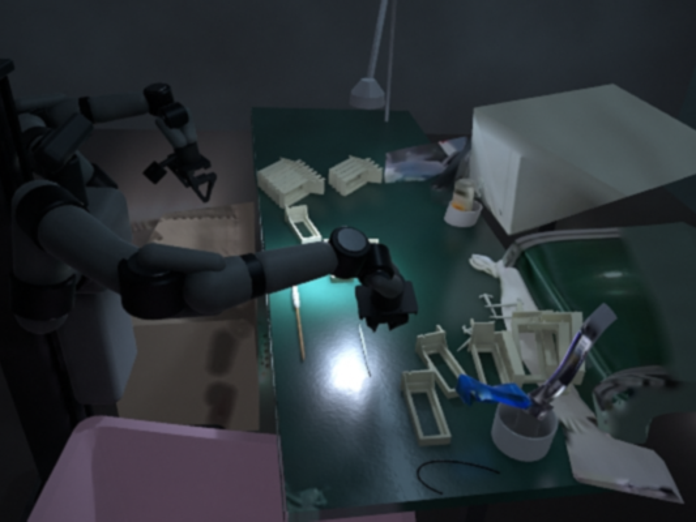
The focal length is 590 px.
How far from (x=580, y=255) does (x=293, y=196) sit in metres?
0.790

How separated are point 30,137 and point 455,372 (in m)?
0.897

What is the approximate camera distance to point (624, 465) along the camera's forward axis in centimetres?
92.2

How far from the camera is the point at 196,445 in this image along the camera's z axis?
119.0 centimetres

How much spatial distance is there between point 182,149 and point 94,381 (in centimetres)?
54.3

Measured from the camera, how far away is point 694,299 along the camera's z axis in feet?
3.762

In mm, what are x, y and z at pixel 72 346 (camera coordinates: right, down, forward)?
(-516, 160, 1108)

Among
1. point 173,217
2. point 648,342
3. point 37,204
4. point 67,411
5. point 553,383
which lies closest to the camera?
point 37,204

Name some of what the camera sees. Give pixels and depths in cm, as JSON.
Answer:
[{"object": "white holder cup", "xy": [455, 215], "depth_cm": 158.2}]

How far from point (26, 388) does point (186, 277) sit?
2.135ft

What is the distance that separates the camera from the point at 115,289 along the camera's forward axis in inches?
30.74

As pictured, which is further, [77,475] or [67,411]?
[67,411]

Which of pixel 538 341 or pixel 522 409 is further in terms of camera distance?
pixel 538 341

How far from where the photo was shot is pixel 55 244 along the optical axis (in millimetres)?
815

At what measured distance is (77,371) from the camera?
3.742ft

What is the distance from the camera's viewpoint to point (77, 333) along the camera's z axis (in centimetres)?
109.3

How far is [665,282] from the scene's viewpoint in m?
1.197

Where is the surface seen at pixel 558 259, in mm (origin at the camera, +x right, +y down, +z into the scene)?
(451, -4, 1277)
